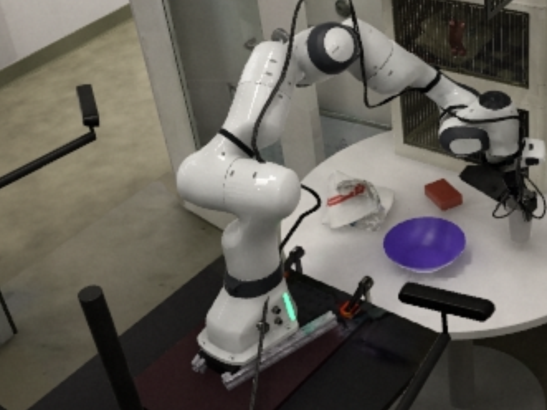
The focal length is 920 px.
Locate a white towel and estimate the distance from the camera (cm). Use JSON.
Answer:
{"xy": [366, 197], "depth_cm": 234.9}

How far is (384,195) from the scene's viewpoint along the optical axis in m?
2.440

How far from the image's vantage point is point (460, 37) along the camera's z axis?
2256 mm

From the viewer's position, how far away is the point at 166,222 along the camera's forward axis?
3.844 meters

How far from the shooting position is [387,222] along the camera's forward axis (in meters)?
2.390

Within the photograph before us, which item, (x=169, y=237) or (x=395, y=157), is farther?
(x=169, y=237)

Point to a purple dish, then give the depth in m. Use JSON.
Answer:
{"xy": [435, 252], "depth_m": 2.254}

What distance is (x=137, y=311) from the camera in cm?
340.6

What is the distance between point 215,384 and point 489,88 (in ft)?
3.368

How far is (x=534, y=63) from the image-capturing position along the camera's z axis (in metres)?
2.169

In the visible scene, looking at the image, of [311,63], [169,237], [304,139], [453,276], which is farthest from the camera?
[169,237]

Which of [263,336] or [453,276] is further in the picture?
[453,276]

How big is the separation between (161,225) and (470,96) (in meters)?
2.028

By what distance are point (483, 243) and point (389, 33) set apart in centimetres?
61.3

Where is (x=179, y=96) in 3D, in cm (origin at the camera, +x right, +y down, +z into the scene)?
(-35.0, -40.4, 343.8)

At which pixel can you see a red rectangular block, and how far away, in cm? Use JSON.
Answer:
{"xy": [442, 187], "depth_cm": 241.6}

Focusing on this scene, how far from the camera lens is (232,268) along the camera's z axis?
1846 mm

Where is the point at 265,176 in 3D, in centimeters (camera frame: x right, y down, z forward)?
(-1.5, -5.4, 170.3)

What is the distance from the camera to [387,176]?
2.564 m

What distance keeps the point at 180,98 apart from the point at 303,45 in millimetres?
1679
